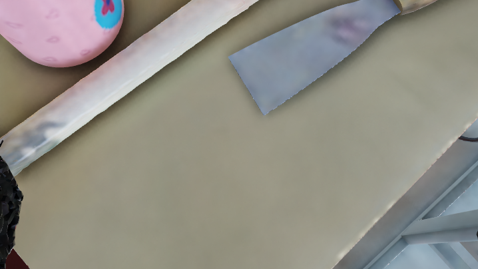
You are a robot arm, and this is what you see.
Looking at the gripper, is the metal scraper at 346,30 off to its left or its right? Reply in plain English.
I'd say right.
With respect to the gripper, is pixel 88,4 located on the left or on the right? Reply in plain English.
Easy: left.
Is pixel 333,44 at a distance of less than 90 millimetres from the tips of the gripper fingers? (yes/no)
no
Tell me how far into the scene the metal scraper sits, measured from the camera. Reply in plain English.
Somewhere near 281 millimetres.
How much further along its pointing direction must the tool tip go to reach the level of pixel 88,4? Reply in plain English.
160 millimetres along the approach axis.
